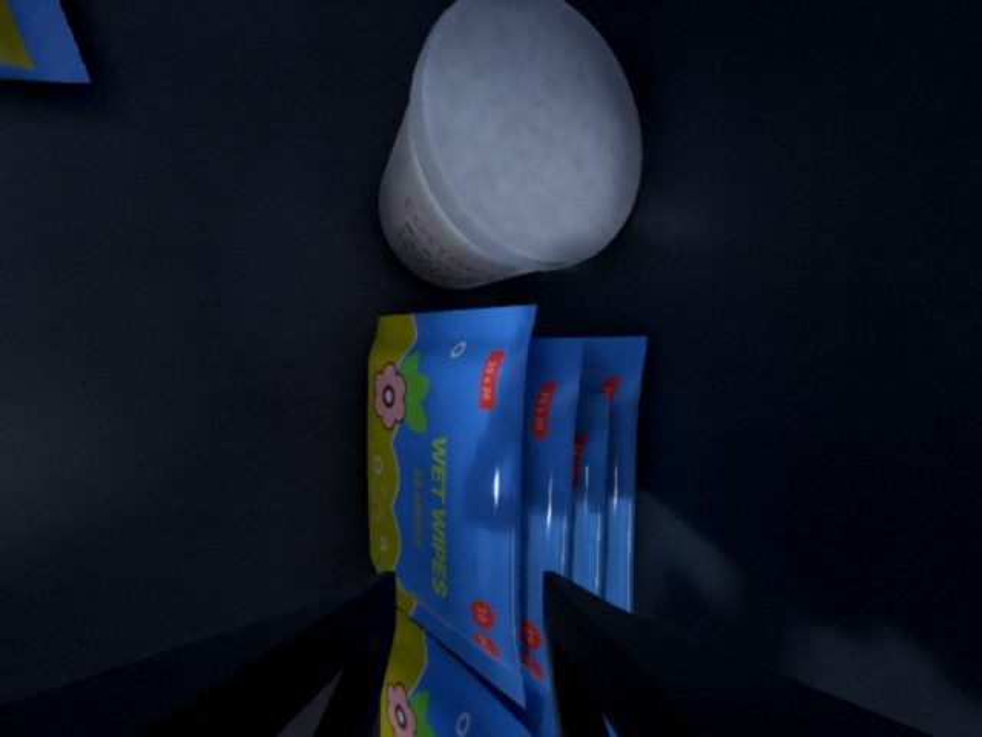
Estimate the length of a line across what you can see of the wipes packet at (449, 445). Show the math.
Real span ≈ 12.8 cm
Edges: (444, 644), (453, 310)
Apparent span = sqrt((453 - 444)^2 + (644 - 310)^2) = 334 px
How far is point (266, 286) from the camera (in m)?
0.149
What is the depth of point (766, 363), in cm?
9.4
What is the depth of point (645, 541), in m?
0.131
